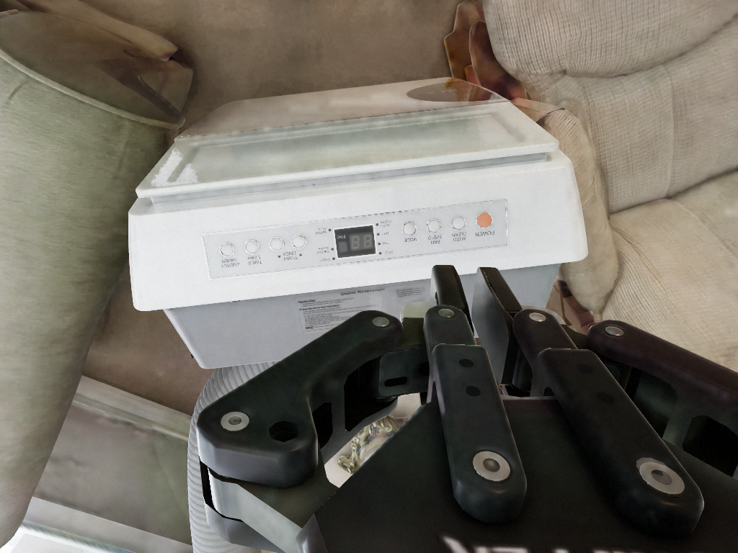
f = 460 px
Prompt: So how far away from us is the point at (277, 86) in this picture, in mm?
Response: 1147 mm

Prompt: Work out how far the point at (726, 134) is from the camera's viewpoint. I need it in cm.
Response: 83.4 cm

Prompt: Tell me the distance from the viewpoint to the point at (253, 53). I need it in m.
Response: 1.114 m

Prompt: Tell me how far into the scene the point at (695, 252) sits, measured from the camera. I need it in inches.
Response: 30.9 in

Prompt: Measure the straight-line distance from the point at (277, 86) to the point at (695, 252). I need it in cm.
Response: 97.4 cm

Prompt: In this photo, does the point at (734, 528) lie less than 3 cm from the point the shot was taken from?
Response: no

